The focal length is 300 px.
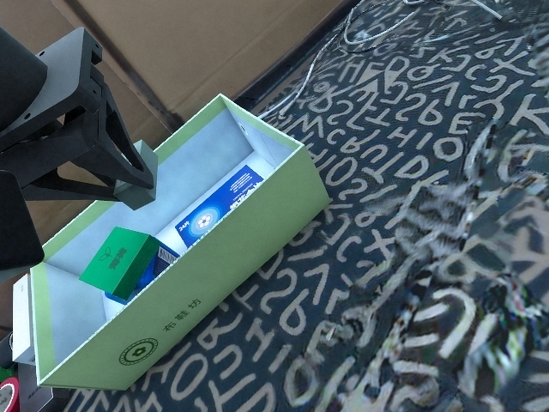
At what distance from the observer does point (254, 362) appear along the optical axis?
25.5cm

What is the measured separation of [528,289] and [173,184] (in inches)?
13.83

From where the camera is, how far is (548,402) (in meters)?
0.175

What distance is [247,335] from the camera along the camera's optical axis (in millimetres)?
272

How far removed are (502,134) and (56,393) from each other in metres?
0.500

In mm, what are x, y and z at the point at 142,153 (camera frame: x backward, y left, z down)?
(-258, 112, -45)

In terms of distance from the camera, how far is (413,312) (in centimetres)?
22.9

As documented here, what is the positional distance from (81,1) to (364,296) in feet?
1.285

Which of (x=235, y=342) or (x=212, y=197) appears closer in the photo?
(x=235, y=342)

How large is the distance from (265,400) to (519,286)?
20.4 cm

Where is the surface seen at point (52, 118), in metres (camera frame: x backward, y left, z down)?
(-0.147, 0.108, -0.042)

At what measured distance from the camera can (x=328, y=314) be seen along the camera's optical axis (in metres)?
0.254

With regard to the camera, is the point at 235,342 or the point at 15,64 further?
the point at 235,342

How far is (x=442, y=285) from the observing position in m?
0.232

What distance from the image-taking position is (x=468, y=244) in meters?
0.242

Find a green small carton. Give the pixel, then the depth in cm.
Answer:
(130,261), 27.5 cm

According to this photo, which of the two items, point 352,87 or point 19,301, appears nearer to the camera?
point 19,301

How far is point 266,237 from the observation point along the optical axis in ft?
0.933
